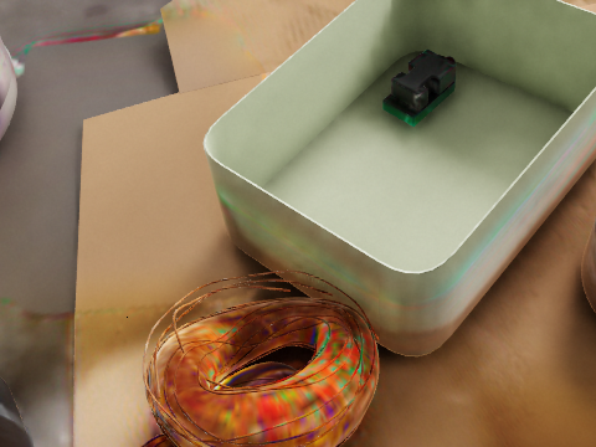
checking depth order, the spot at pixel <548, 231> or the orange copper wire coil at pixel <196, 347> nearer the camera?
the orange copper wire coil at pixel <196, 347>
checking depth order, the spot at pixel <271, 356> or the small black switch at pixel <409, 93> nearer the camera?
the spot at pixel <271, 356>
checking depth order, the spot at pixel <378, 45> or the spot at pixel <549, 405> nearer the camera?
the spot at pixel <549, 405>
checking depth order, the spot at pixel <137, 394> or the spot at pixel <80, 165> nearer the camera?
the spot at pixel <137, 394>
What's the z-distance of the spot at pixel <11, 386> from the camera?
~36.6 cm
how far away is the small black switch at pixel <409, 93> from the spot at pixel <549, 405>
~18.2 cm
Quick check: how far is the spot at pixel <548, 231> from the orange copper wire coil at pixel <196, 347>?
~18.5 cm
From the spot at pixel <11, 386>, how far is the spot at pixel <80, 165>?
~14.2 cm
